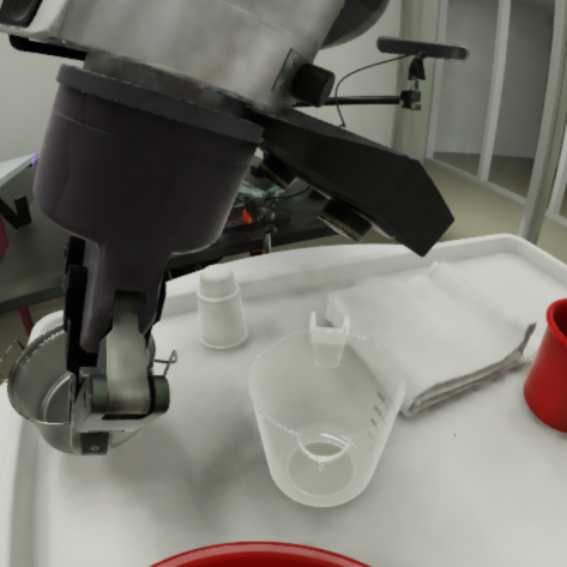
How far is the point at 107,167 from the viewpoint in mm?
99

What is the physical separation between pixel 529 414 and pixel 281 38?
0.315 m

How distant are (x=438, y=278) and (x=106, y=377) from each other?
0.361 metres

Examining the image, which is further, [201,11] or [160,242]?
[160,242]

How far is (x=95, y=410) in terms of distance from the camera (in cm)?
10.2

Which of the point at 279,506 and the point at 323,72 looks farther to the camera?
the point at 279,506

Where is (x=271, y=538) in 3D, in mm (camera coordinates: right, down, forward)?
(-10, 148, 197)

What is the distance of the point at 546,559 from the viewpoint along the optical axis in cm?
16.0

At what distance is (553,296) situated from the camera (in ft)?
1.384

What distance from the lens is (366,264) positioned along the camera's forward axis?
453mm

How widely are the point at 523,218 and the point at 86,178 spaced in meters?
1.738

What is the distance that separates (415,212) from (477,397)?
9.02 inches

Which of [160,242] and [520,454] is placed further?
[520,454]

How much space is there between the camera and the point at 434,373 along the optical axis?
27.3 cm

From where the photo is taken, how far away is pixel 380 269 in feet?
1.516

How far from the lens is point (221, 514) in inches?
8.34

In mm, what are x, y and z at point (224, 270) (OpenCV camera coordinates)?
(-50, -11, 334)
